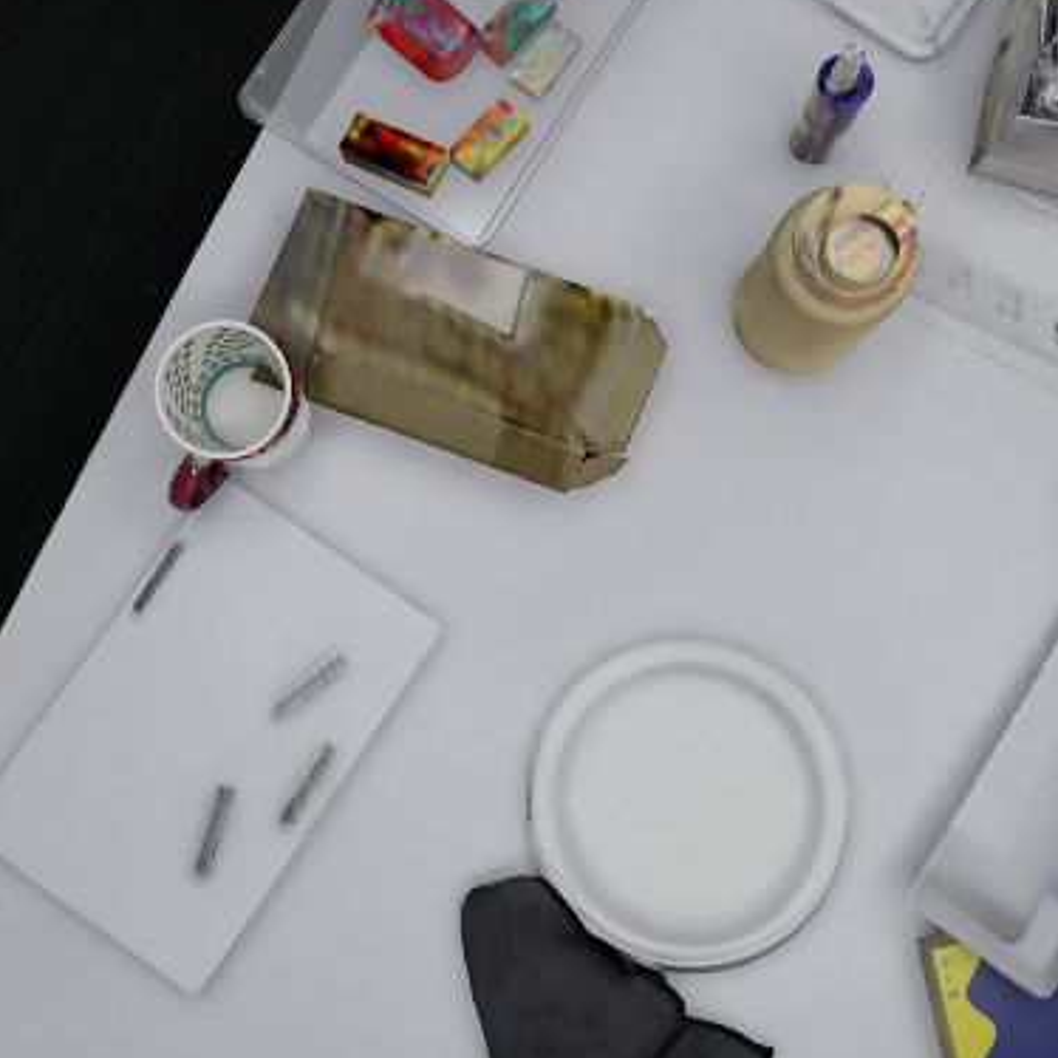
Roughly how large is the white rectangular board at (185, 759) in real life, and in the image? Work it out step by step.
Real size ≈ 29.8 cm
Edges: (80, 913), (330, 549)
Size in the image = √((330 - 80)² + (913 - 549)²) = 442 px
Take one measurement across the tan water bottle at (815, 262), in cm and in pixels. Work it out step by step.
Real size ≈ 8.7 cm
Edges: (778, 225), (878, 325)
Size in the image = √((878 - 778)² + (325 - 225)²) = 141 px
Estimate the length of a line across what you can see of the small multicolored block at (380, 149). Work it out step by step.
Real size ≈ 7.7 cm
Edges: (345, 134), (443, 176)
Size in the image = √((443 - 345)² + (176 - 134)²) = 107 px
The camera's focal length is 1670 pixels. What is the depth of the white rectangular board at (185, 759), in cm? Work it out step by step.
Distance = focal length · real size / size in the image = 1670 · 29.8 / 442 = 112.6 cm
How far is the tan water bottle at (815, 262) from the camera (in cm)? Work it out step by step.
Distance = focal length · real size / size in the image = 1670 · 8.7 / 141 = 103.0 cm
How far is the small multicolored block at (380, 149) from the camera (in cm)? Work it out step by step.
Distance = focal length · real size / size in the image = 1670 · 7.7 / 107 = 120.2 cm
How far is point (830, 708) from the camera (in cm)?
117.4
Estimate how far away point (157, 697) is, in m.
1.167
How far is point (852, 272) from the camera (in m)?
0.965
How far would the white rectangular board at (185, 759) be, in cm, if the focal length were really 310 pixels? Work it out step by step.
Distance = focal length · real size / size in the image = 310 · 29.8 / 442 = 20.9 cm
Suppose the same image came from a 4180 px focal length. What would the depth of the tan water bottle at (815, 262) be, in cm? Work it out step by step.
Distance = focal length · real size / size in the image = 4180 · 8.7 / 141 = 257.9 cm
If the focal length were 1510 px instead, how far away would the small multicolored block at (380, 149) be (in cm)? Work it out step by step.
Distance = focal length · real size / size in the image = 1510 · 7.7 / 107 = 108.7 cm
